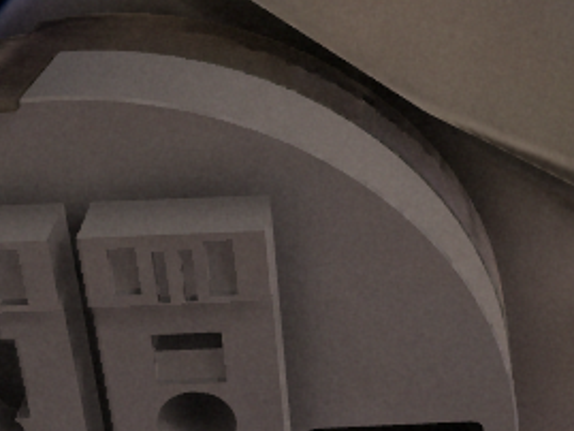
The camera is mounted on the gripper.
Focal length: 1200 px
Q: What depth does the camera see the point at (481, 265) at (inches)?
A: 6.3in or so.
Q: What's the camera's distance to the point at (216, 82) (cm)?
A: That's 14.5cm.
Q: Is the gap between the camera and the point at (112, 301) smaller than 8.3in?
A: yep
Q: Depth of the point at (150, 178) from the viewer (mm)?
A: 143mm.
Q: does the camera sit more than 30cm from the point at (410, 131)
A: nope
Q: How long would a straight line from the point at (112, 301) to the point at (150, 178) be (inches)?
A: Somewhere around 0.6in.
